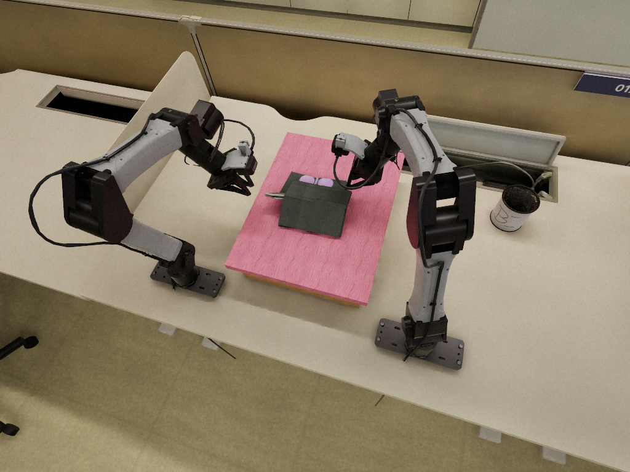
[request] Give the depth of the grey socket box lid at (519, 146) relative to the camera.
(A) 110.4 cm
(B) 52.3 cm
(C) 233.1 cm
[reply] A
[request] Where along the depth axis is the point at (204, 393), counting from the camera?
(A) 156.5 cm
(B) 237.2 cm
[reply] A
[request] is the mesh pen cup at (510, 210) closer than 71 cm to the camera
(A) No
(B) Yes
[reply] A
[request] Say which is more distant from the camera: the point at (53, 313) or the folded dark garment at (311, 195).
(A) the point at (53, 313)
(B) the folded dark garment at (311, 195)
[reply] A
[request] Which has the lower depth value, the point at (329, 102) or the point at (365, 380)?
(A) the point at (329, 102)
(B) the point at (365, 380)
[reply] B
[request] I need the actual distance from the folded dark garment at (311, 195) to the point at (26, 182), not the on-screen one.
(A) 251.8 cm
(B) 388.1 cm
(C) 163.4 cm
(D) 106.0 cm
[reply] D
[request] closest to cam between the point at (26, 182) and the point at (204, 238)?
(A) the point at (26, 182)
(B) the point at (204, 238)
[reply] B
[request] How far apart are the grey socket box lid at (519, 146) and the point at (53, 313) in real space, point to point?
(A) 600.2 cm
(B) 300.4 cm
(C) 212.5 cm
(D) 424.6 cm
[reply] C
